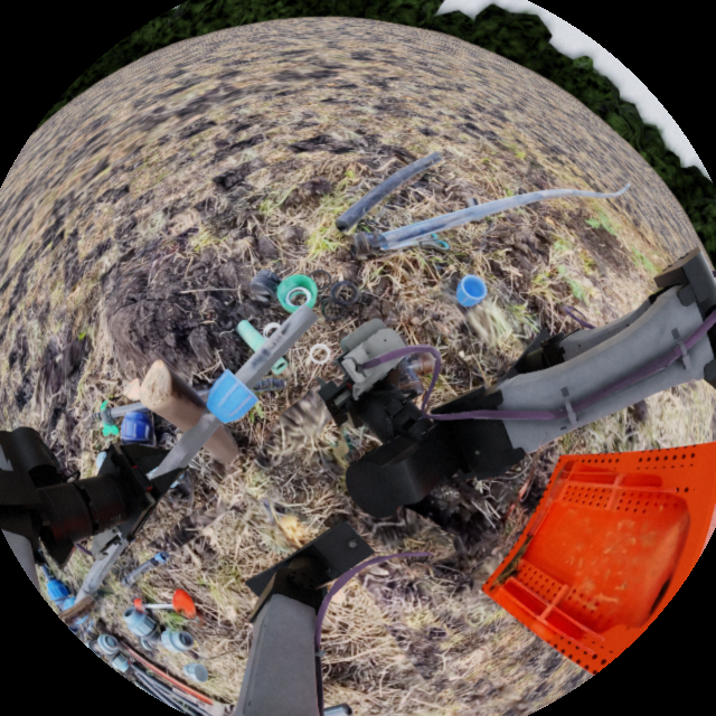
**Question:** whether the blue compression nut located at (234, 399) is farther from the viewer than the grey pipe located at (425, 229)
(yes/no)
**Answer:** no

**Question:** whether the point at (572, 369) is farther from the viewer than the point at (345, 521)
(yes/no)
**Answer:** no

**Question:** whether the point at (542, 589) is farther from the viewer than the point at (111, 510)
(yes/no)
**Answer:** yes

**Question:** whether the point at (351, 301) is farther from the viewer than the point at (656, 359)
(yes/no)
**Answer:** yes

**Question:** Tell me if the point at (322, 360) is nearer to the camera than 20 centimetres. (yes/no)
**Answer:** no

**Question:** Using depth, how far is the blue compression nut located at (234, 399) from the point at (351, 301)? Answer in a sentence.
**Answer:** Going straight from the blue compression nut located at (234, 399) to the point at (351, 301) covers 28.3 centimetres.

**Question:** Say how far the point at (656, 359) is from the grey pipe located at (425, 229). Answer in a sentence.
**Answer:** Measured in 3D, the distance from the point at (656, 359) to the grey pipe located at (425, 229) is 35.0 centimetres.

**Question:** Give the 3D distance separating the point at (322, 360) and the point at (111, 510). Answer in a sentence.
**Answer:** The direct distance between the point at (322, 360) and the point at (111, 510) works out to 37.3 centimetres.

